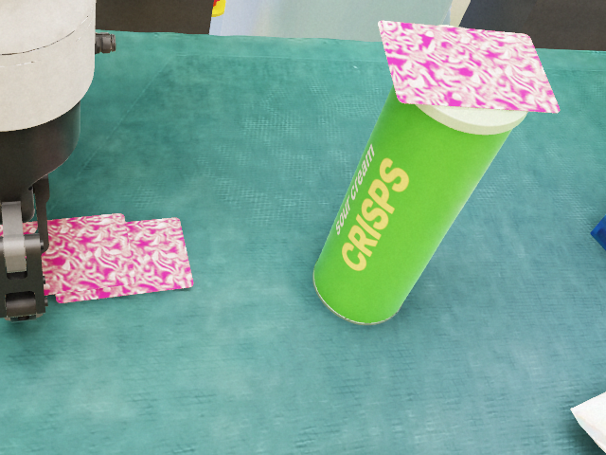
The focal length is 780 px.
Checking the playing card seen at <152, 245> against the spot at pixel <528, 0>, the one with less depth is the playing card seen at <152, 245>.
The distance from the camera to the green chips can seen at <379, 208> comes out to 44 centimeters.
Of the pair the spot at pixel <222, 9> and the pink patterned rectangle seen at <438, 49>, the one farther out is the spot at pixel <222, 9>.
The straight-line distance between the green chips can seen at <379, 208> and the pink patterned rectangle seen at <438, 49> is 10 centimeters.
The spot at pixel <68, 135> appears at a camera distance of 39 centimeters.
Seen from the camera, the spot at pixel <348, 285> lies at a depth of 50 centimeters.
